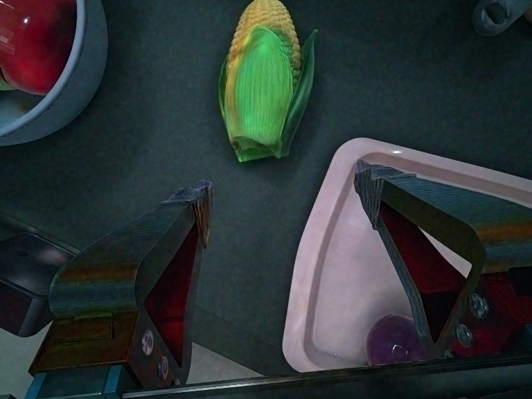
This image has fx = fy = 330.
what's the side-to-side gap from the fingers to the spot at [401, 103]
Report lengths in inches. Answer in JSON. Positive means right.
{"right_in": 3.2}
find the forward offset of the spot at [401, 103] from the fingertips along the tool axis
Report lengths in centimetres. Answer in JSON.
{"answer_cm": 7.3}
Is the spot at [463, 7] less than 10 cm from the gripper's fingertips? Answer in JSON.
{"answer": false}
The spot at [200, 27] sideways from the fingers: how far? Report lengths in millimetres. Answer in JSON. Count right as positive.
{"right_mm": -41}
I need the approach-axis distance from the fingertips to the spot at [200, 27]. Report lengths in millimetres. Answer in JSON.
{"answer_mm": 104}
